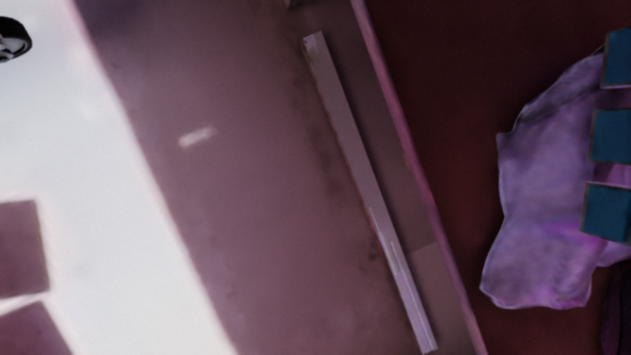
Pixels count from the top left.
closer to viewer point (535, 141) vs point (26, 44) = point (535, 141)
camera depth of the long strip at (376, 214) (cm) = 102
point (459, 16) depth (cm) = 21
